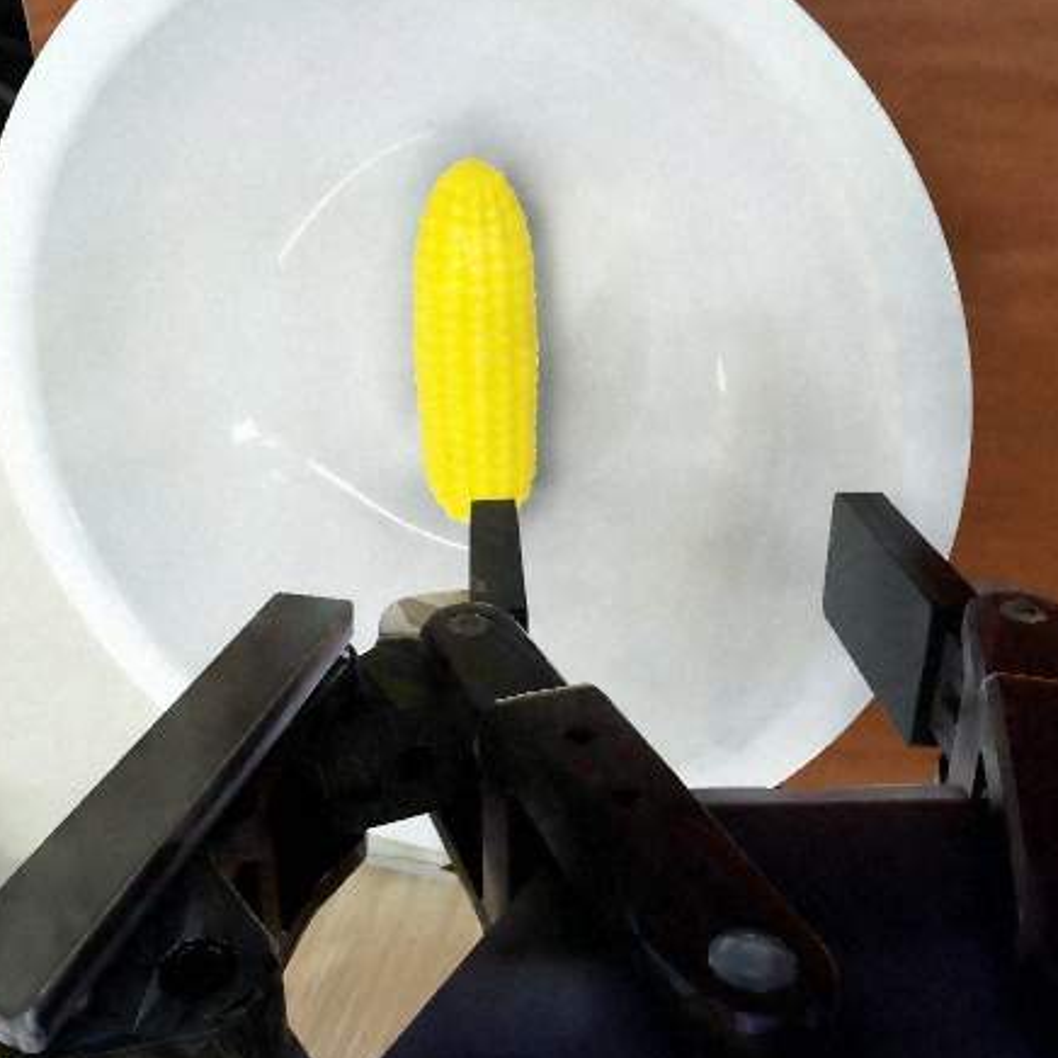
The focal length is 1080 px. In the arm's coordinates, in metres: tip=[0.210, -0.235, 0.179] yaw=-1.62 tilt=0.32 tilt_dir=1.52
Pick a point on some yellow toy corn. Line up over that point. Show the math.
Yellow toy corn: at (481, 299)
Going straight down, the gripper lands at: (730, 375)
Gap right in the image ~ -0.054 m
Gap up in the image ~ 0.020 m
Image right, in the arm's axes = (cos(yaw), sin(yaw)) = (cos(-1.62), sin(-1.62)) = (-0.049, -0.999)
Image up, in the arm's axes = (-sin(yaw), cos(yaw)) = (0.999, -0.049)
Move = gap right * image right + gap up * image up = -0.054 * (-0.049, -0.999) + 0.020 * (0.999, -0.049) = (0.023, 0.053) m
Target = tip + move = (0.210, -0.235) + (0.023, 0.053) = (0.233, -0.182) m
Distance to move = sqrt(0.023**2 + 0.053**2) = 0.058 m
Lined up already (within 0.02 m)? 0.058 >= 0.02, so no
